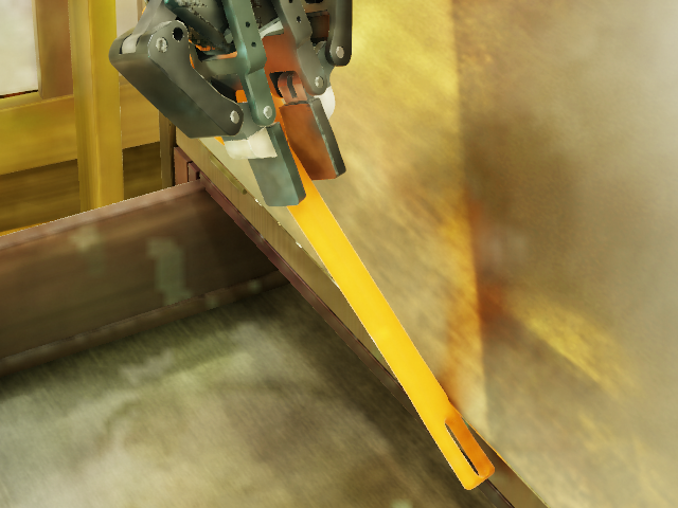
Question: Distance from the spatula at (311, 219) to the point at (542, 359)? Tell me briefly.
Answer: Around 0.119 m, point to point.

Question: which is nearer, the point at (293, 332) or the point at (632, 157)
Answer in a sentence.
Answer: The point at (632, 157) is in front.

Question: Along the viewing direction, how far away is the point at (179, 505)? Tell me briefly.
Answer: Approximately 0.862 m.

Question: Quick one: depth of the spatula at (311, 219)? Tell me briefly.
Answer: Close to 0.730 m.

